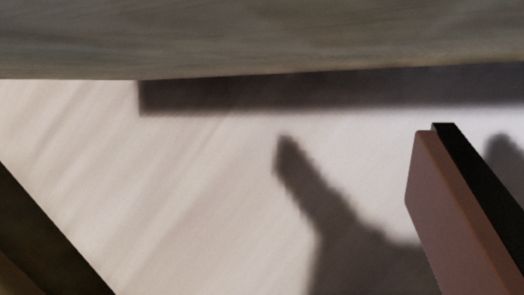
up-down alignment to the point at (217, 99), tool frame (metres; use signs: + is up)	-0.049
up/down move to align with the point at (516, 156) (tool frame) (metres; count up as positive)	-0.044
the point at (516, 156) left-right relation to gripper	right
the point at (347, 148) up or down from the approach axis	down
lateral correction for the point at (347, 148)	right
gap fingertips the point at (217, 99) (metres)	0.137
